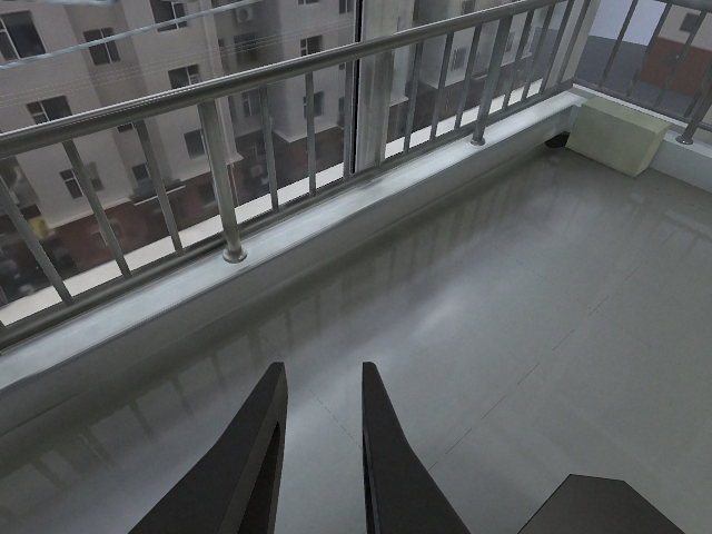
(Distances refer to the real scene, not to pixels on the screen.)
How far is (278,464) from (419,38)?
1.344m

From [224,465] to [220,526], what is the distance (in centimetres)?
1.3

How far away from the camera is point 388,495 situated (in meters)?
0.076

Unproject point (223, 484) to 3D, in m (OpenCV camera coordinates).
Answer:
(-0.023, 0.038, 0.078)

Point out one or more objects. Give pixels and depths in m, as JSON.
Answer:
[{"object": "metal balcony railing", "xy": [21, 326], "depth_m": 0.968}]

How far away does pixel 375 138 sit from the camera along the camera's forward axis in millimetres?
1398

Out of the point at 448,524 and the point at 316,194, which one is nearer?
the point at 448,524

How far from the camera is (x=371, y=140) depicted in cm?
141.5

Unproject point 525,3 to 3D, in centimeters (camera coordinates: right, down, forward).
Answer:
(55.8, -86.5, 149.0)

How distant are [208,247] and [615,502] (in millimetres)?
1019

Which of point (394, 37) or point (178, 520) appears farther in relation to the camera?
point (394, 37)

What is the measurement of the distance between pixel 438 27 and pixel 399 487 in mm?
1419

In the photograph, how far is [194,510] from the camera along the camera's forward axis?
73 mm

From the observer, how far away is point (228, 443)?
89mm

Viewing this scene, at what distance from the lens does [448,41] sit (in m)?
1.350

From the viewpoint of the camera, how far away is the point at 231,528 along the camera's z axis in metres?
0.077

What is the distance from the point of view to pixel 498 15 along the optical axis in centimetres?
142.6

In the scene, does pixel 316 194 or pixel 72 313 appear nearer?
pixel 72 313
